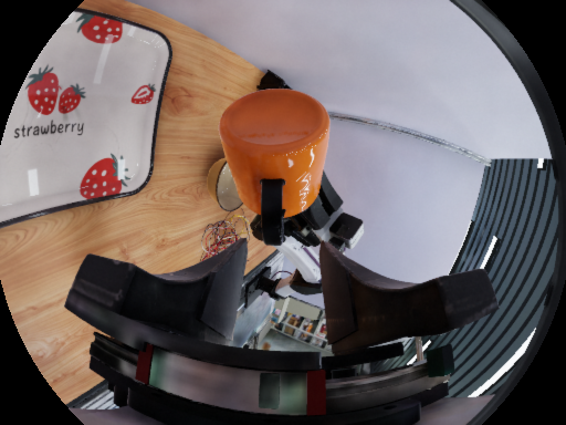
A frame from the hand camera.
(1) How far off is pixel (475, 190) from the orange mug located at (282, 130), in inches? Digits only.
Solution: 41.3
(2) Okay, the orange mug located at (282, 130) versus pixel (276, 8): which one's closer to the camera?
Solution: orange mug located at (282, 130)
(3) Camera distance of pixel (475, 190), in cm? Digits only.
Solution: 63.3
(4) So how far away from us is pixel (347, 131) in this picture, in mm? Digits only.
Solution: 852
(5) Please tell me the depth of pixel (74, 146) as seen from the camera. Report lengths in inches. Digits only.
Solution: 5.9
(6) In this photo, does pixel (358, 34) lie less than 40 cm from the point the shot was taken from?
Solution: Yep.
